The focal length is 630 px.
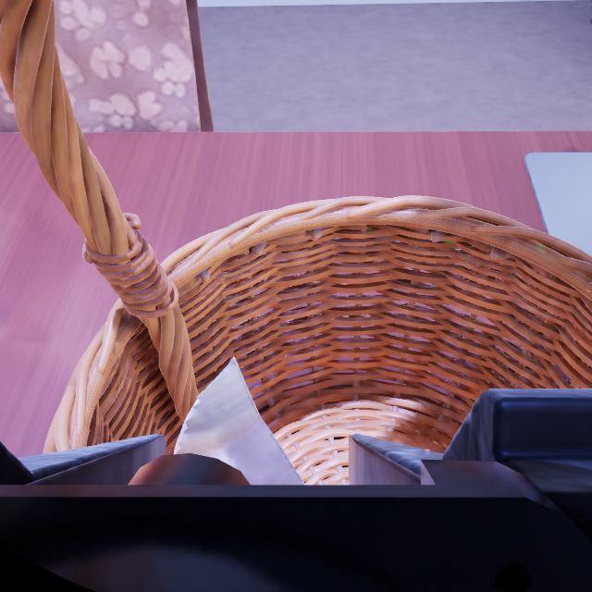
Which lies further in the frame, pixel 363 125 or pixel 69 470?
pixel 363 125

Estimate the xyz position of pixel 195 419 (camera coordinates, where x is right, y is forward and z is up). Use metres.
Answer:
(-0.023, 0.144, -0.028)

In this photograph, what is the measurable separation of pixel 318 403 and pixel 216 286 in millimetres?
88

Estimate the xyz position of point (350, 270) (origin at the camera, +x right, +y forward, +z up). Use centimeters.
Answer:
(2.1, 24.3, 1.0)

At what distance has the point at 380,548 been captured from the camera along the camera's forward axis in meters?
0.040

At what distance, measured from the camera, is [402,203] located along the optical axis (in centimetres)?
21.9

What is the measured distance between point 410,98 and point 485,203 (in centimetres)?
158.2

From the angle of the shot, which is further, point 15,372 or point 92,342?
point 15,372

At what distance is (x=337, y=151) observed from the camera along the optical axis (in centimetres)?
42.6

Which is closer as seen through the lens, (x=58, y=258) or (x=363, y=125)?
(x=58, y=258)

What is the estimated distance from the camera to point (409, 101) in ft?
6.057

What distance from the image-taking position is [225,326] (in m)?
0.243

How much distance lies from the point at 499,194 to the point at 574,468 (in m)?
0.351

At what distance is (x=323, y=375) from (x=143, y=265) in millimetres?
134

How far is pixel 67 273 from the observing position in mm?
357

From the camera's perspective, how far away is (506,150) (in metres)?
0.419

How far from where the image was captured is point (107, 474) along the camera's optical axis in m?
0.105
